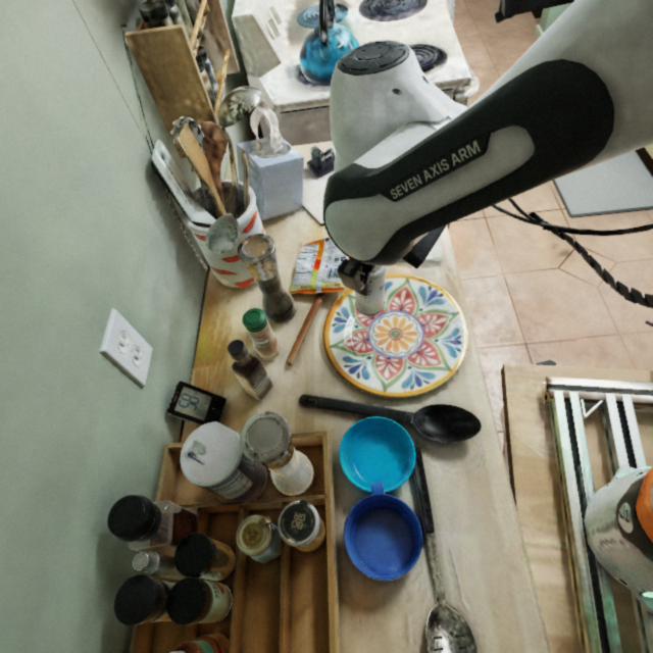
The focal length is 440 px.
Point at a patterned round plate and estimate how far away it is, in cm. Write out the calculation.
Location: (420, 363)
Endpoints: (329, 362), (463, 312)
Apparent size = √((463 - 329)² + (362 - 312)²) = 143 px
Physical size ≈ 26.4 cm
Distance = focal length × physical size / apparent size = 440 × 26.4 / 143 = 81.2 cm
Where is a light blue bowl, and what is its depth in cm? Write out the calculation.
Location: (369, 439)
Endpoints: (338, 454), (415, 454)
Apparent size = 415 - 338 = 77 px
Physical size ≈ 11.6 cm
Distance = focal length × physical size / apparent size = 440 × 11.6 / 77 = 66.3 cm
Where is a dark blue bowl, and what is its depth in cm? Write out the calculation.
Location: (370, 540)
Endpoints: (354, 564), (409, 507)
Apparent size = √((409 - 354)² + (564 - 507)²) = 79 px
Physical size ≈ 10.7 cm
Distance = focal length × physical size / apparent size = 440 × 10.7 / 79 = 59.6 cm
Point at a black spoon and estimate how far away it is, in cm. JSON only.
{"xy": [427, 419], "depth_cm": 72.2}
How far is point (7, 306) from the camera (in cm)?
42.9
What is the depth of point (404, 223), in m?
0.348
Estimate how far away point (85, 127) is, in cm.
58.0
